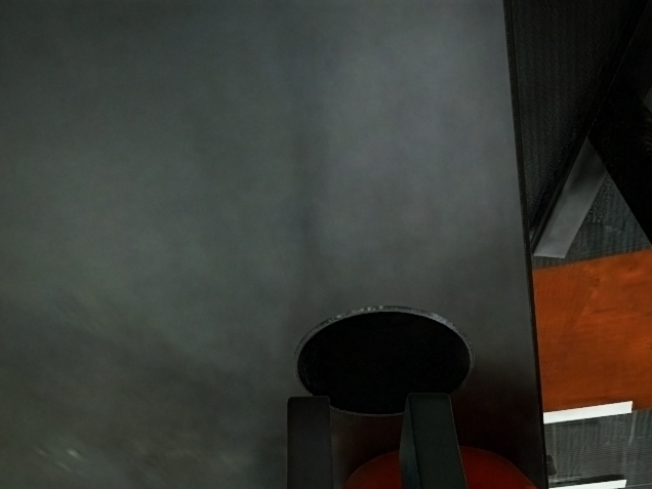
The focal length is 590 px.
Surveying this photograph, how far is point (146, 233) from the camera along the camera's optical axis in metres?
0.201

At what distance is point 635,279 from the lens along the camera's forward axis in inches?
49.26

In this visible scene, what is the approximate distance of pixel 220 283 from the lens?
217 millimetres

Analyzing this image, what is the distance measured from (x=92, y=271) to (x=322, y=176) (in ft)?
0.306

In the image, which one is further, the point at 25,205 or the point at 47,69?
the point at 25,205

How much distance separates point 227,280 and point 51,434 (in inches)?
5.76

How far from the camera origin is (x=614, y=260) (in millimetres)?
1217

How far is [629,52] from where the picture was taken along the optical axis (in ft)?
2.800

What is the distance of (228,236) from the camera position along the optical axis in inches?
7.94

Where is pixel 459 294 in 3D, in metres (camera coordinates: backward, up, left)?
(-0.220, -0.019, -0.050)

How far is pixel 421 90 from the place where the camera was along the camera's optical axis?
0.165 metres

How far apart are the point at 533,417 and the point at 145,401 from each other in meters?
0.179

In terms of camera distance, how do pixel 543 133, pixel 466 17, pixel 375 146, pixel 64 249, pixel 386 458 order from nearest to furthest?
1. pixel 466 17
2. pixel 375 146
3. pixel 64 249
4. pixel 386 458
5. pixel 543 133

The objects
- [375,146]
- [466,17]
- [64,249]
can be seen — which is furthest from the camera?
[64,249]

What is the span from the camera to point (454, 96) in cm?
16.6

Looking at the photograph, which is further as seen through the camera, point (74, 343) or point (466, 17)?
point (74, 343)

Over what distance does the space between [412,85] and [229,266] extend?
0.091 metres

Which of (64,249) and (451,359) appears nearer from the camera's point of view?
(64,249)

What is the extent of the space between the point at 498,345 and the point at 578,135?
33.08 inches

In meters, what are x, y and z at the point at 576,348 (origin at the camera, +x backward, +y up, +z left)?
(-1.409, -0.246, -0.596)

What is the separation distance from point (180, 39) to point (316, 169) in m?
0.054

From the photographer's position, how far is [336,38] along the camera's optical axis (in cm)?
15.5

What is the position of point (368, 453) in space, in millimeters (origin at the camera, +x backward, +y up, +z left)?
(-299, -106, -21)
